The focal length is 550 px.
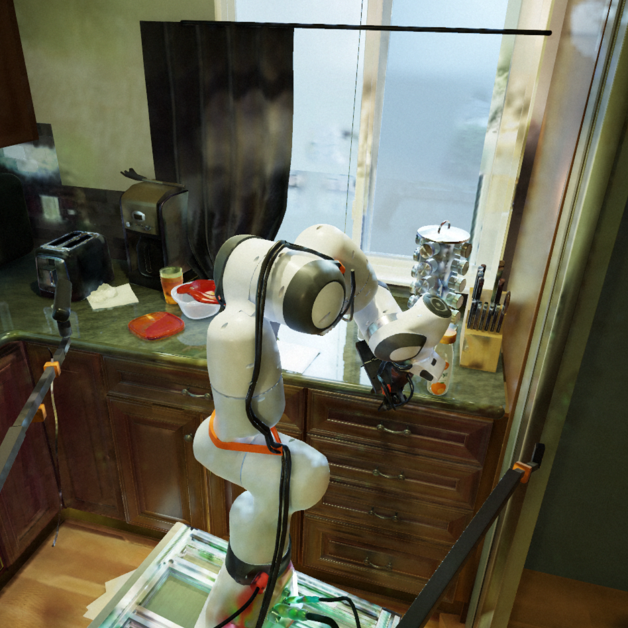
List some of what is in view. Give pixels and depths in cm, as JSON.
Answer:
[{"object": "drawer", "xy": [363, 413], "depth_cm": 157.0}]

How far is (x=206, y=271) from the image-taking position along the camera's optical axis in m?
2.053

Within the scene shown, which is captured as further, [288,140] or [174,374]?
[288,140]

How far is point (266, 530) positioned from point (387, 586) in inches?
43.58

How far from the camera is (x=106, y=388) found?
178.0cm

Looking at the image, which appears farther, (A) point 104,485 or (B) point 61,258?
(A) point 104,485

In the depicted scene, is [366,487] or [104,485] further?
[104,485]

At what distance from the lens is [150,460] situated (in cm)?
187.0

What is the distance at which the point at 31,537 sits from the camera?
1.966 m

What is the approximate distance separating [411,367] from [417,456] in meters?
0.506

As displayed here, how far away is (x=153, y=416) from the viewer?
70.09 inches

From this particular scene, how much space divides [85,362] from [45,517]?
70.4 cm

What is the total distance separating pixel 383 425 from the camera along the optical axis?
1584 mm

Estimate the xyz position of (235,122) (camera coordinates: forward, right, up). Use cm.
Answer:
(186.2, -26.6, 65.0)

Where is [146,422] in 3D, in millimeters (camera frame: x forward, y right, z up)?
(1809, -554, -361)

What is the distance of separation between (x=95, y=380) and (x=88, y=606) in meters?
0.791

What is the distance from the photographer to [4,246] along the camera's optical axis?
85.04 inches

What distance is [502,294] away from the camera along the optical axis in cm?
158.9
